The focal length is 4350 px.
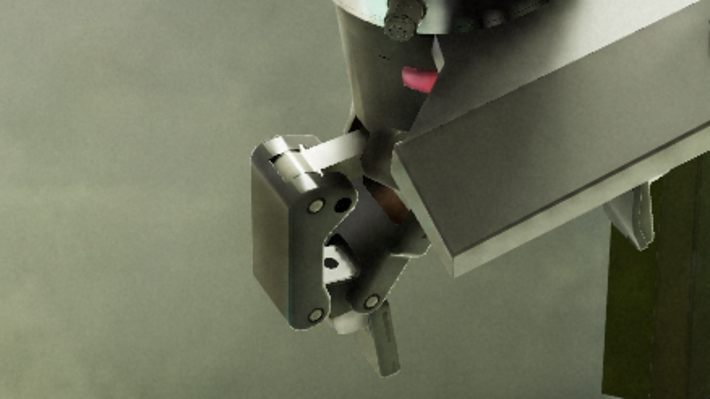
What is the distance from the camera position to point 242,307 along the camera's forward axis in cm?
321.1

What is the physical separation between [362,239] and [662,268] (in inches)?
79.23

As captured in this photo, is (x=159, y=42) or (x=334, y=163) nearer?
(x=334, y=163)

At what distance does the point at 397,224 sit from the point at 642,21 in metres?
0.14

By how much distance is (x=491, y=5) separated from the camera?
121.4 centimetres

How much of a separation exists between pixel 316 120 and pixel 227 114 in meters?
0.09

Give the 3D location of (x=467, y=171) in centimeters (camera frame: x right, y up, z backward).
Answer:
(3.1, 0.8, -118.9)

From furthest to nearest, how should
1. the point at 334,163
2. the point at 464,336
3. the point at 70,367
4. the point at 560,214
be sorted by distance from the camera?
the point at 464,336
the point at 70,367
the point at 334,163
the point at 560,214

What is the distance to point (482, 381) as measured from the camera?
3382mm

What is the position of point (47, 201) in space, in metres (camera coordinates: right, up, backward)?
(-0.217, -0.002, -3.080)

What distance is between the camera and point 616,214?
1.38m

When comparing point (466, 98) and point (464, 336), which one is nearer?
point (466, 98)

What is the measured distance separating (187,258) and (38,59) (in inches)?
8.14

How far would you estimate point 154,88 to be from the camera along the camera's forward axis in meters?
3.13

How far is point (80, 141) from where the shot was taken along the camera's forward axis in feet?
10.14

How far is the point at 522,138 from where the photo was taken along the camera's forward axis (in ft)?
3.92

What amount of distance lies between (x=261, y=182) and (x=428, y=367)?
2.06 m

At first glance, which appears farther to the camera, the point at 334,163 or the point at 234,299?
the point at 234,299

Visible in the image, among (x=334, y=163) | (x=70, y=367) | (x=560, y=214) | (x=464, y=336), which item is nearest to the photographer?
(x=560, y=214)

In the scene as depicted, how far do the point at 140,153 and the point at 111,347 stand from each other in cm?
14.2

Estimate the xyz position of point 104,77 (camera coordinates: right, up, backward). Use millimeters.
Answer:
(-179, 87, -3099)

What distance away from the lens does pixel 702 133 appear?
1200 mm

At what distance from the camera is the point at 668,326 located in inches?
130.57
